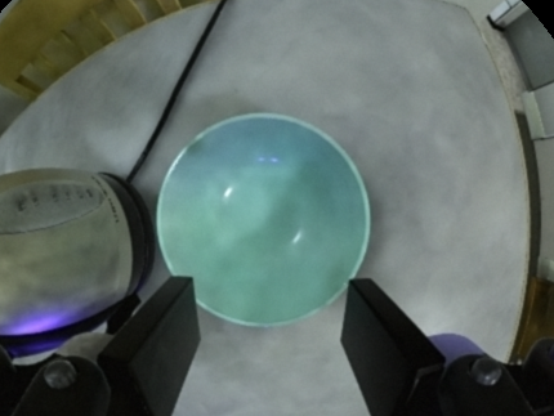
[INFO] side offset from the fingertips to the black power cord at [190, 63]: left: 8.2 cm
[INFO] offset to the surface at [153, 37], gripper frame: left: 14.3 cm, up: 24.0 cm and forward: 19.3 cm
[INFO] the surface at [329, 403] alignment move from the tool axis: right: 8.0 cm and down: 22.8 cm
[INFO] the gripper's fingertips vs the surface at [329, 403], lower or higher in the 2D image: higher
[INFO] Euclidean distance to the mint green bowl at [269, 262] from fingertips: 15.6 cm
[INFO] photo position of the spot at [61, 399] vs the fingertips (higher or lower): lower
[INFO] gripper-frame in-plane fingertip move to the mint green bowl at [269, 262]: right: 0.2 cm and down: 3.3 cm
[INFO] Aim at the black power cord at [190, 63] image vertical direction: up
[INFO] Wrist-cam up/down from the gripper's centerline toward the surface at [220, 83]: up
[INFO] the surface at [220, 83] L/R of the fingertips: left
